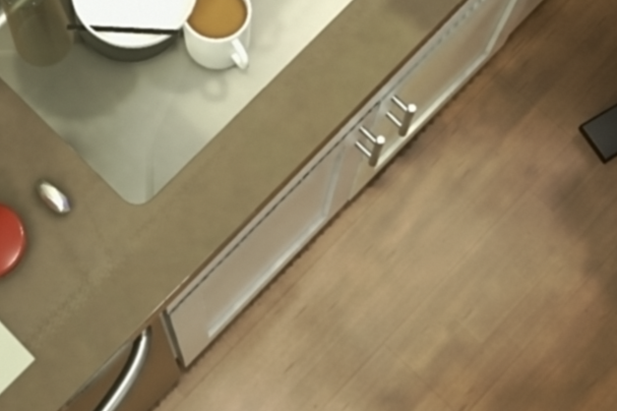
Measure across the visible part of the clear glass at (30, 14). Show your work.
Real size ~ 7.2 cm
Edges: (8, 22), (61, 4)
Size in pixels = sqrt((61 - 8)**2 + (22 - 4)**2) = 56 px
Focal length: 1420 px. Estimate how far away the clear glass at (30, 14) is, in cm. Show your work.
Distance from the camera = focal length * real size / size in pixels = 1420 * 7.2 / 56 = 182.6 cm
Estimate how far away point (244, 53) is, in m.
1.82
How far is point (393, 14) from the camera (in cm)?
171.0
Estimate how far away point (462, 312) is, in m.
2.48
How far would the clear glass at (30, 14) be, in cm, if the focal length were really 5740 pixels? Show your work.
Distance from the camera = focal length * real size / size in pixels = 5740 * 7.2 / 56 = 738.0 cm
